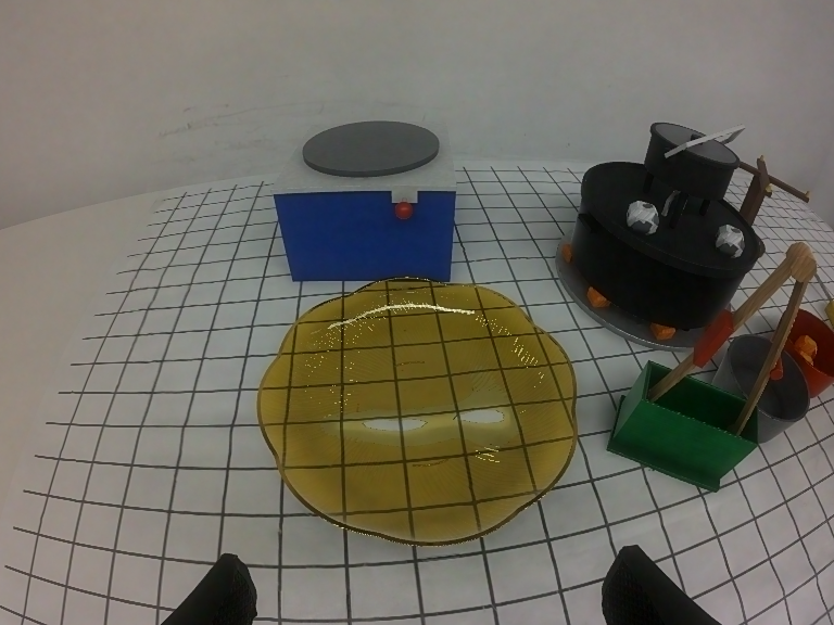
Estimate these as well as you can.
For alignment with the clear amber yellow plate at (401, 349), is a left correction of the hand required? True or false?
True
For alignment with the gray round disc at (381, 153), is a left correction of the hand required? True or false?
True
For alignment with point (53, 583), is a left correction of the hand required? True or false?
True
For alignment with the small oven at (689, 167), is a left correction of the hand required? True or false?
False
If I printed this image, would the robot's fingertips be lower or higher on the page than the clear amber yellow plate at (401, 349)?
Lower
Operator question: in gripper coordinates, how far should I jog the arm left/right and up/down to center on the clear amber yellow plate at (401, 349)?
Left 2.0 cm, then down 6.4 cm
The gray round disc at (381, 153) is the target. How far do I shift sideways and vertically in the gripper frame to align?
Left 4.2 cm, then up 11.3 cm
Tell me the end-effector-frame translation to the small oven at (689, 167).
Right 24.9 cm, then up 11.8 cm, then forward 28.6 cm
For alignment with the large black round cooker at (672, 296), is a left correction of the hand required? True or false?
False
